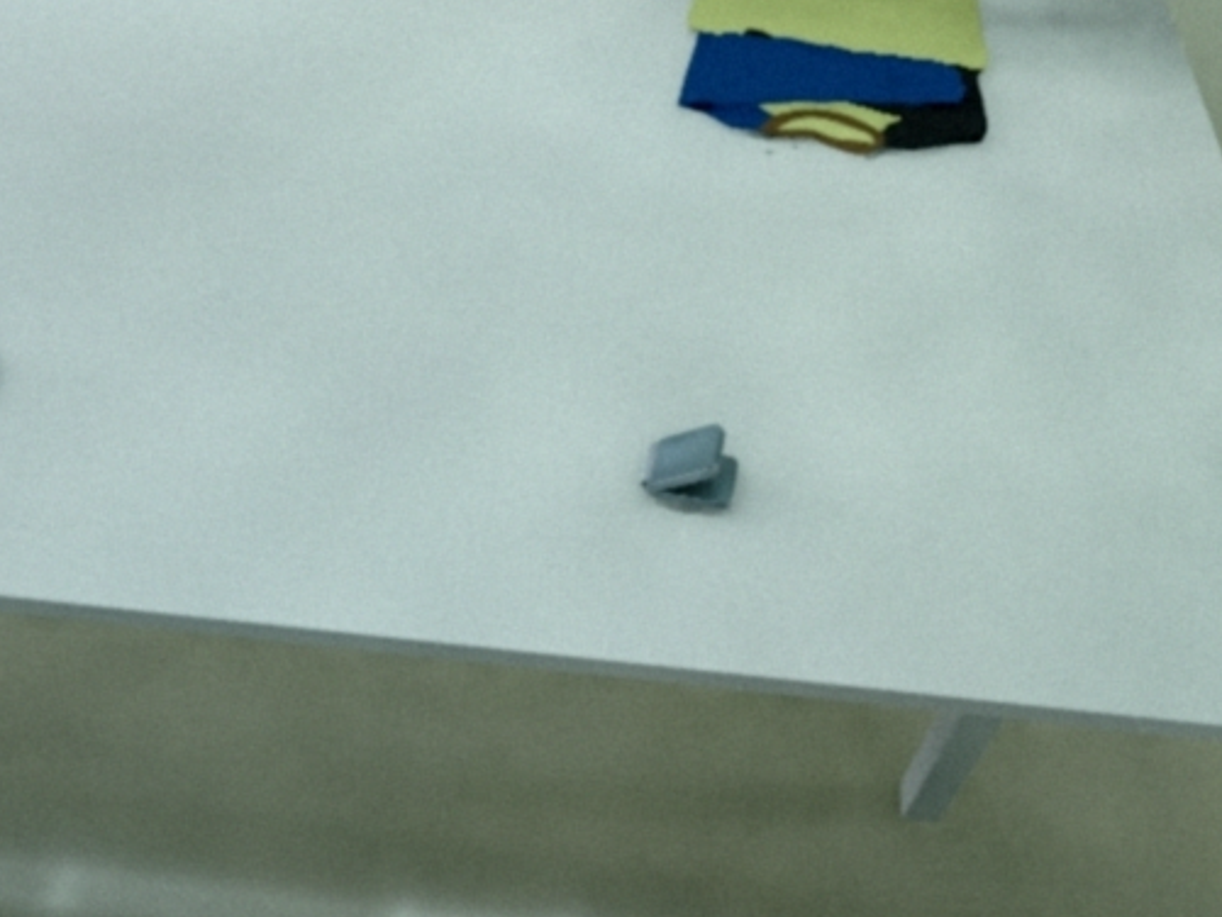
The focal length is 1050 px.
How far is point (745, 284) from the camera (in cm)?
97.8
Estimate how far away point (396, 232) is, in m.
0.990
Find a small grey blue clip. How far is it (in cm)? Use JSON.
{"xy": [698, 481], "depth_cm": 81.1}
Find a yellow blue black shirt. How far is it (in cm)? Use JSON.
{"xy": [854, 76], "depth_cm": 120.3}
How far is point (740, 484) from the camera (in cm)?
82.6
